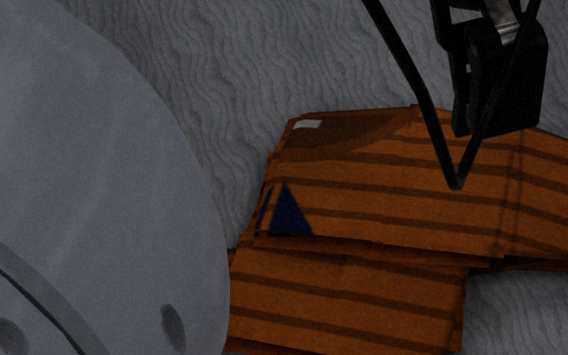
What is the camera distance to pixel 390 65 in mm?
1311

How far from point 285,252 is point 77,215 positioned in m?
0.816

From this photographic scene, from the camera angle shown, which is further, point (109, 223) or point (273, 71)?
point (273, 71)

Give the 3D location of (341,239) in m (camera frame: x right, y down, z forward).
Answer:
(0.035, 0.038, 1.177)

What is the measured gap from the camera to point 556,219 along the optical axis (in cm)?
117.6

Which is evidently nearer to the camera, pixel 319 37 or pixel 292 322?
pixel 292 322

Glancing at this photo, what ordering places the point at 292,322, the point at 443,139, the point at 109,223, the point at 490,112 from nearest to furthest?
the point at 109,223, the point at 443,139, the point at 490,112, the point at 292,322

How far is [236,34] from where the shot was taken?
52.69 inches

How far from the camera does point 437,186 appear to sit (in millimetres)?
1188

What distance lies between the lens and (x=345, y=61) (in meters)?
1.316

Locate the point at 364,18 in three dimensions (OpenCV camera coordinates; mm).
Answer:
(57, -113, 1344)

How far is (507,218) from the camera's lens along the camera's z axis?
1.166m

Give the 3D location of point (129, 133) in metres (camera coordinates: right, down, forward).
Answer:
(-0.031, -0.009, 0.384)

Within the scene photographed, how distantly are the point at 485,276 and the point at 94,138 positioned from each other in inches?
32.45

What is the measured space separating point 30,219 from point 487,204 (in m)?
0.835

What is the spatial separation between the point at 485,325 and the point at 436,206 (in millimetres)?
80

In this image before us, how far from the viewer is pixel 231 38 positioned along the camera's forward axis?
1.335 metres

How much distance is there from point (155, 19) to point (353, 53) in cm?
14.6

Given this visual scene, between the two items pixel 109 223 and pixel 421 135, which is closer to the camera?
pixel 109 223

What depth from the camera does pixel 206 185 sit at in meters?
0.402

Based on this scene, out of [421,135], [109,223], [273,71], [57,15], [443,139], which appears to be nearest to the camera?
[109,223]

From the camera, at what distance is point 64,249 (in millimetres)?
358
